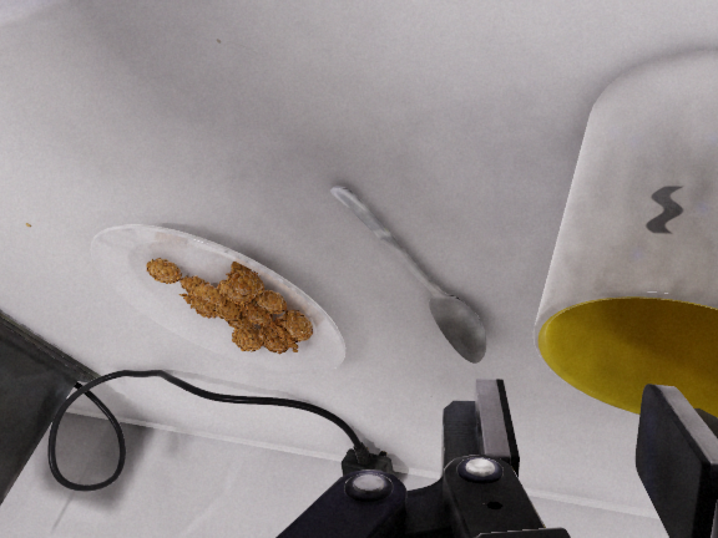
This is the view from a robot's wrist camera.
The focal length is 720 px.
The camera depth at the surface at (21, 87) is 39.5 centimeters.
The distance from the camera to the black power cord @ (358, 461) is 73.2 centimeters.
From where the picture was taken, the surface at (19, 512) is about 105.7 centimeters away.
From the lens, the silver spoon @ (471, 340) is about 43.4 centimeters away.
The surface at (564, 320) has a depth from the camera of 24.6 centimeters.
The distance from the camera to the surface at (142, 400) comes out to 92.2 centimeters.
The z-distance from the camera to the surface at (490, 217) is 34.3 centimeters.
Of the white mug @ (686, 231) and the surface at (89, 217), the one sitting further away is the surface at (89, 217).
